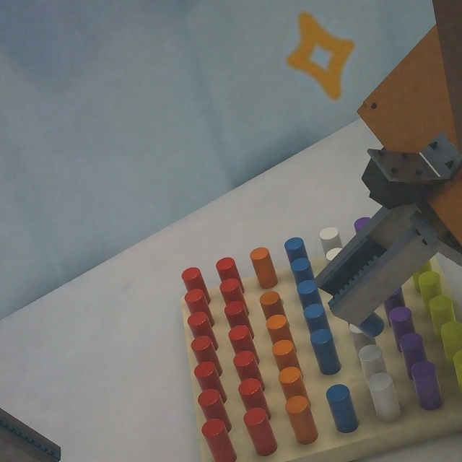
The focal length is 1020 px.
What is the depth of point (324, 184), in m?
0.875
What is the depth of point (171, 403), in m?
0.713
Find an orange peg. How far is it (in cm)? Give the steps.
Pixel: (262, 256)
Edge pixels: (257, 248), (270, 287)
Span in the image = sqrt((270 - 257)**2 + (287 - 248)**2) = 41 px
Actual span ~ 3.1 cm
Depth = focal length * actual span / span in the image = 1020 * 3.1 / 41 = 77.1 cm
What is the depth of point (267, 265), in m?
0.748
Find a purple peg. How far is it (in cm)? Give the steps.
Pixel: (425, 393)
Edge pixels: (415, 388), (438, 382)
Span in the image = sqrt((438 - 415)**2 + (388 - 382)**2) = 24 px
Actual span ~ 1.4 cm
Depth = focal length * actual span / span in the image = 1020 * 1.4 / 24 = 59.5 cm
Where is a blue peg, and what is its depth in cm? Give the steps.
Pixel: (320, 346)
Edge pixels: (318, 329), (332, 374)
Span in the image = sqrt((332 - 318)**2 + (374 - 329)**2) = 47 px
Actual span ~ 3.1 cm
Depth = focal length * actual span / span in the image = 1020 * 3.1 / 47 = 67.3 cm
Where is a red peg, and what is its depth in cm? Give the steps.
Pixel: (261, 431)
Edge pixels: (251, 408), (269, 455)
Span in the image = sqrt((269 - 251)**2 + (455 - 408)**2) = 50 px
Actual span ~ 3.2 cm
Depth = focal length * actual span / span in the image = 1020 * 3.2 / 50 = 65.3 cm
